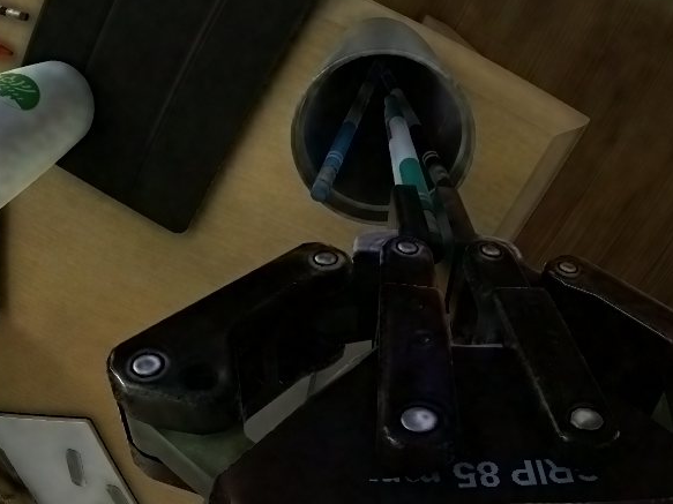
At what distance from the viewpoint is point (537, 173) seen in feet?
1.425

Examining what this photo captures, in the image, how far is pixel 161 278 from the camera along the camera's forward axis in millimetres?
507

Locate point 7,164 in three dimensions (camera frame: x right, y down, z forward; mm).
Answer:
(-196, -51, 297)

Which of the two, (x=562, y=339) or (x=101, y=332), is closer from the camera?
(x=562, y=339)

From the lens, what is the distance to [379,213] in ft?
0.854

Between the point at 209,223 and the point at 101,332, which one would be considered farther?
the point at 101,332

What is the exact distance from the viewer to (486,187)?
44.3cm

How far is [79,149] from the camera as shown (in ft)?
1.432

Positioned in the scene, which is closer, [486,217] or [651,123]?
[486,217]

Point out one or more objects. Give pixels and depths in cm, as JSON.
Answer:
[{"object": "white slab", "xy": [51, 456], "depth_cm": 64.5}]

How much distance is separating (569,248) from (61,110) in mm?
1235

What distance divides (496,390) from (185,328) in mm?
55

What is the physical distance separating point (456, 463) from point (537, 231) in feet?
4.316

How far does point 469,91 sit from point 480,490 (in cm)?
37.5

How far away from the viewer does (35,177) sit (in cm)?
34.7

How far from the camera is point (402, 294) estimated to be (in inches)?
4.05

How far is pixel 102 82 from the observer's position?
0.408m

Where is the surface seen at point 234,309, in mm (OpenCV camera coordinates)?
(-19, 11, 105)
